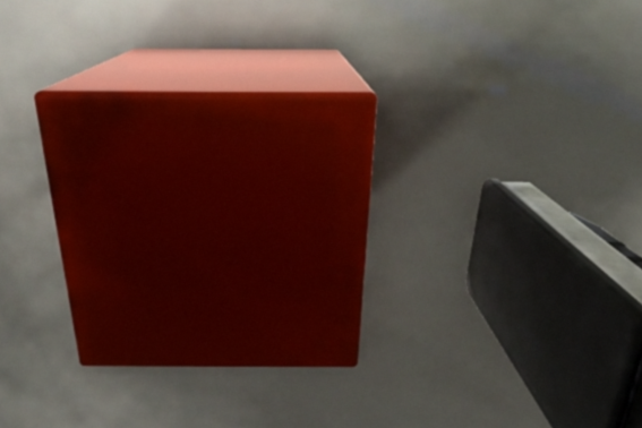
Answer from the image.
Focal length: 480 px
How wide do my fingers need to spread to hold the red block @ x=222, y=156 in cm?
4.9

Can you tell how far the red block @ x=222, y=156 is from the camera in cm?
7.1

